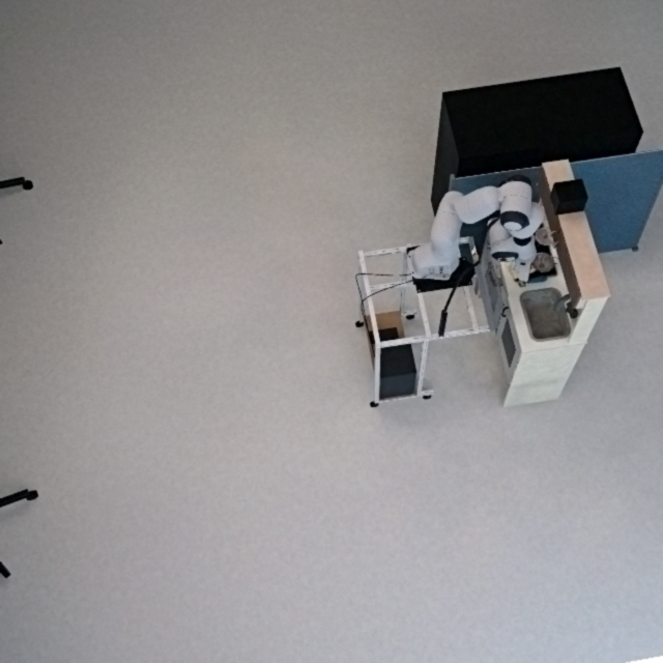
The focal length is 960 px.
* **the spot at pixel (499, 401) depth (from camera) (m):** 4.69
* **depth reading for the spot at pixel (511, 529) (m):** 4.42
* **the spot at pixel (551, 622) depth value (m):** 4.24
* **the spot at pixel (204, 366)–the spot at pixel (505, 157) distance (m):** 1.78
